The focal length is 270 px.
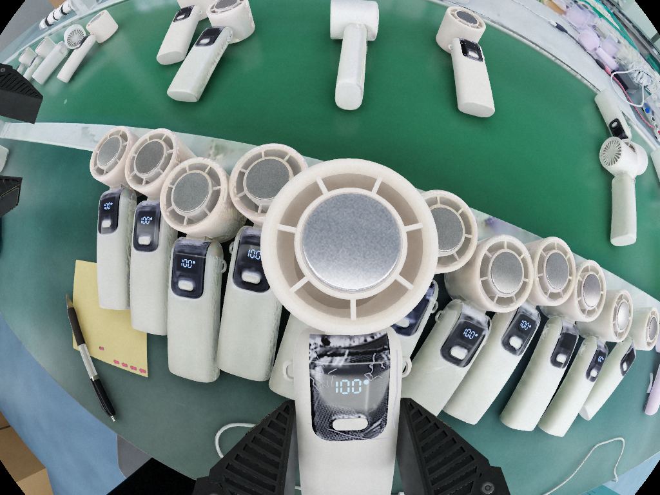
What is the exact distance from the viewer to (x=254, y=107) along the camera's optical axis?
0.827ft

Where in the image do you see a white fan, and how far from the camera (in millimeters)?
[202, 63], 230 millimeters

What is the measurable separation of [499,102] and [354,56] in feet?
0.65

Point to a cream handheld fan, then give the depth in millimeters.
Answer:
(350, 256), 76 millimeters

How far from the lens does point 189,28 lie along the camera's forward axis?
250mm

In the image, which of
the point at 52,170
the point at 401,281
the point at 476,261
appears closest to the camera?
the point at 401,281

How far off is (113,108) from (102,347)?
31.4 centimetres

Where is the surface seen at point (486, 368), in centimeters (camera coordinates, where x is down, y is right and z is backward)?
(9.3, 11.9, -16.8)

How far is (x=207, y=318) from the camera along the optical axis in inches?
6.90

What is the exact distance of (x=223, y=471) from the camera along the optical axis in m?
0.06

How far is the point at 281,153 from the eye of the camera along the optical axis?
0.17 meters

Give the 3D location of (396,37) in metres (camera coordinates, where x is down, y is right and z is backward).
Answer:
(-0.279, 0.089, -0.277)

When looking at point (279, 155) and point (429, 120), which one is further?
point (429, 120)

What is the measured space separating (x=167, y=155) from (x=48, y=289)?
0.26 m

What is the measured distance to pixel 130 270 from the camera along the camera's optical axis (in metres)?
0.18

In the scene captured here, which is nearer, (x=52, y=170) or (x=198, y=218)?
(x=198, y=218)

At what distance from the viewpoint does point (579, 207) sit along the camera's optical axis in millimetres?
238

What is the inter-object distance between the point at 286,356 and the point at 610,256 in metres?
0.42

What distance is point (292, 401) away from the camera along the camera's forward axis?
0.10 meters
